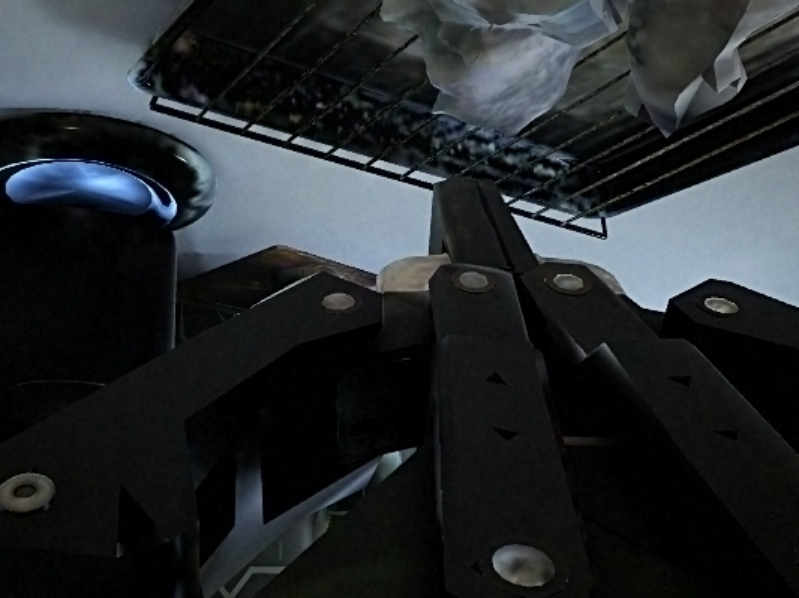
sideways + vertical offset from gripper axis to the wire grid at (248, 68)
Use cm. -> left 4.2; down 3.2
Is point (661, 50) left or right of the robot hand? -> right
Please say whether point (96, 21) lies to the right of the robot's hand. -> No
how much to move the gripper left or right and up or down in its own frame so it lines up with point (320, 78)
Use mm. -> left 11; down 54
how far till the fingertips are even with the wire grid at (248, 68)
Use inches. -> 8.8
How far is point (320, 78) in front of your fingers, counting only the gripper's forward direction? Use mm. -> 286
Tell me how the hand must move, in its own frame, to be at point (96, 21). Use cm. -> left 10.6; down 2.1; forward 25.9
